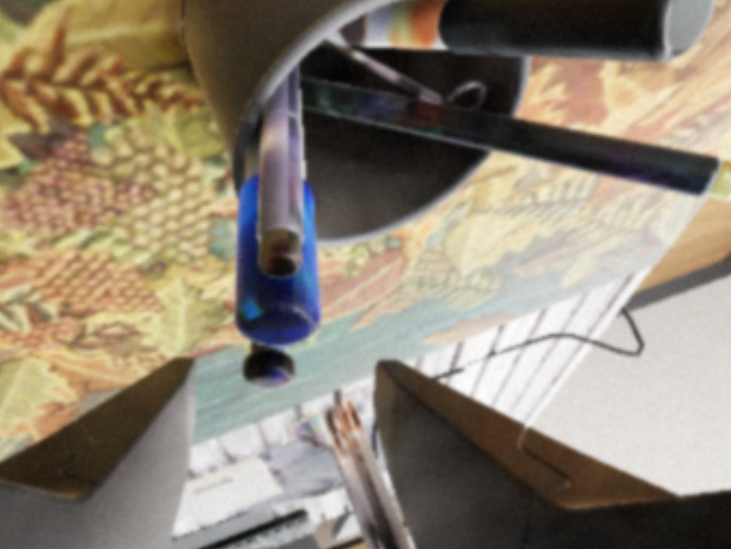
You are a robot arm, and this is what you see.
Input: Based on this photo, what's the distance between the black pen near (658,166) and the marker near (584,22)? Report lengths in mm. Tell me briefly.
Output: Straight line: 61 millimeters.
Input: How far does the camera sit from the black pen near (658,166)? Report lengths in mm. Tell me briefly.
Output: I'd say 150 millimeters.
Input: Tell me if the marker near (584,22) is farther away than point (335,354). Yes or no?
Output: no
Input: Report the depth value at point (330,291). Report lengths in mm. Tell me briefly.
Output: 357 millimeters.
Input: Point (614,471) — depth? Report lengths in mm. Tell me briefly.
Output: Around 69 millimeters.
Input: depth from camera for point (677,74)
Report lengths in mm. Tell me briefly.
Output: Maybe 336 millimeters.
